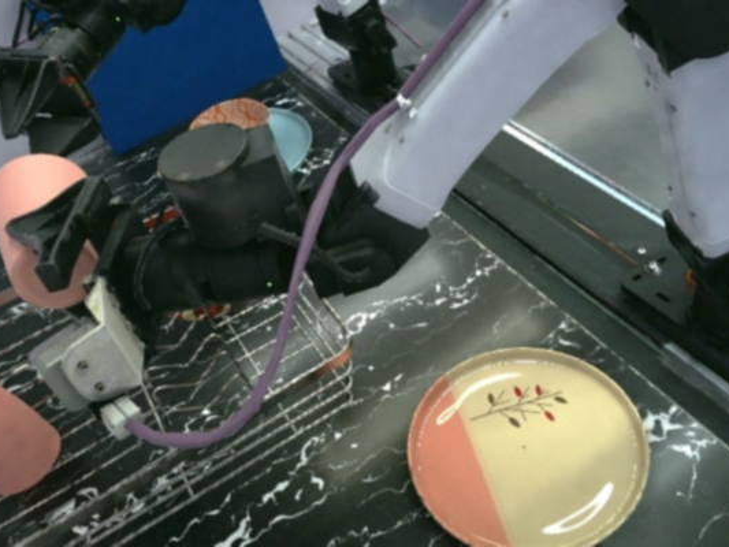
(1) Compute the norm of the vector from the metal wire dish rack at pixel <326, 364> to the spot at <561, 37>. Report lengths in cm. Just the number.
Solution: 33.4
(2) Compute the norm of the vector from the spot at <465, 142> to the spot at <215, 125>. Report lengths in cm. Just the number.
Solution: 15.6
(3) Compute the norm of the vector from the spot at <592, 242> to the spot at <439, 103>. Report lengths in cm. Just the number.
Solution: 44.2
